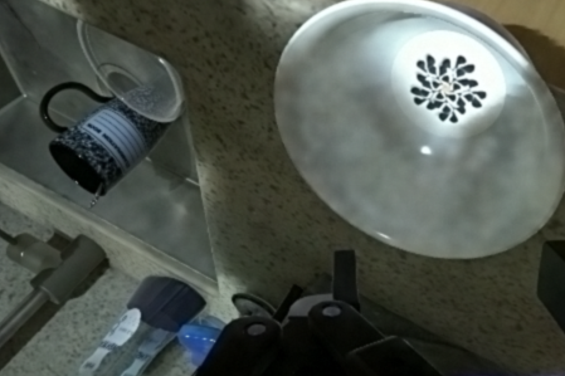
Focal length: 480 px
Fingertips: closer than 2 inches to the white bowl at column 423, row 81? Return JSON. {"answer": false}
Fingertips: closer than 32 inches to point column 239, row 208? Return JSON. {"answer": true}
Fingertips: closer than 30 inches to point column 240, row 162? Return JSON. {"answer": true}
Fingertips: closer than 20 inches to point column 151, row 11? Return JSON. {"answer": true}
